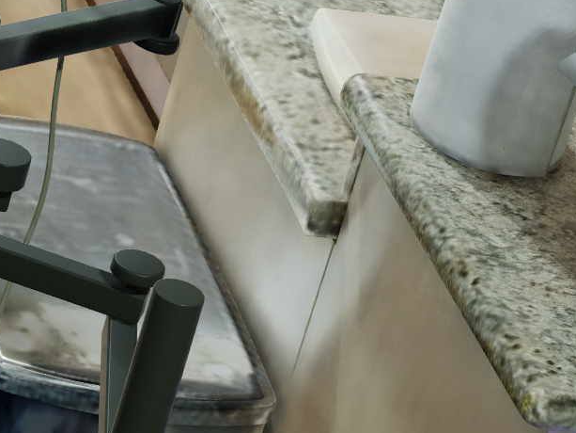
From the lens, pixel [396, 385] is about 11.5 ft away.
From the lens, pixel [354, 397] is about 11.8 ft away.
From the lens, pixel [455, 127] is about 11.5 ft away.
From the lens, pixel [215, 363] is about 12.3 ft away.
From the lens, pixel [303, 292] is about 12.2 ft away.
